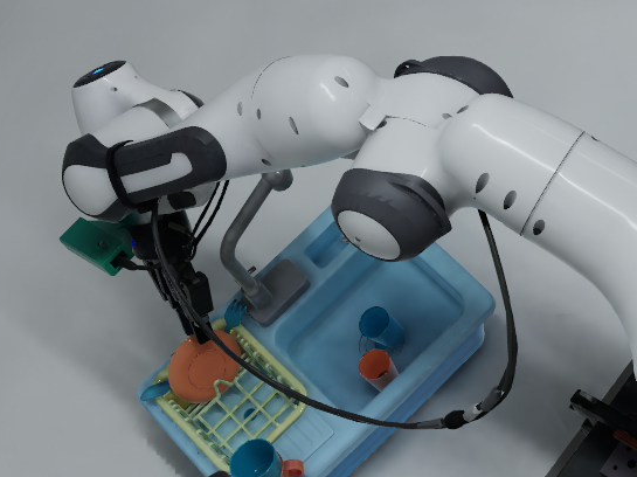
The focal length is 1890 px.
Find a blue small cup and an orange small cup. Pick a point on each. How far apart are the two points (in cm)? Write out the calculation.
Blue small cup: at (385, 333), depth ≈ 226.6 cm
Orange small cup: at (375, 361), depth ≈ 227.5 cm
Offset in the image plane ≈ 3.6 cm
Depth offset = 227.5 - 226.6 = 0.9 cm
Straight-line distance = √(offset in the image plane² + depth offset²) = √(3.6² + 0.9²) = 3.7 cm
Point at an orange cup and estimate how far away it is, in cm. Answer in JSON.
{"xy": [291, 465], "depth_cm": 217.0}
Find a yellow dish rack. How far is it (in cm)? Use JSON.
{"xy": [167, 402], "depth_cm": 231.4}
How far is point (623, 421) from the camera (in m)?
2.042
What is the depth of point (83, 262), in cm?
259.5
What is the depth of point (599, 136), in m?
2.379
